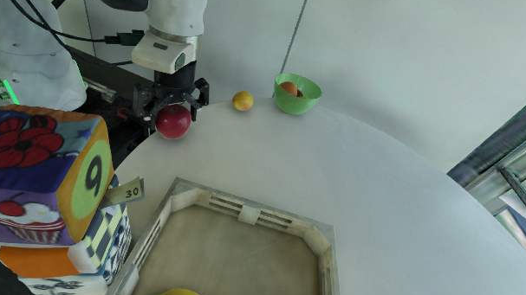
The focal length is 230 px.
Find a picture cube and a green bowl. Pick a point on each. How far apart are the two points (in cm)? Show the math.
Picture cube: at (62, 169), depth ≈ 15.4 cm
Green bowl: at (287, 100), depth ≈ 67.3 cm
Offset in the image plane ≈ 24.1 cm
Depth offset = 67.3 - 15.4 = 51.9 cm
Straight-line distance = √(offset in the image plane² + depth offset²) = √(24.1² + 51.9²) = 57.2 cm
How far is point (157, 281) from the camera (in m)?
0.312
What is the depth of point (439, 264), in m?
0.447
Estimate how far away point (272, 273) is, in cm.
35.5
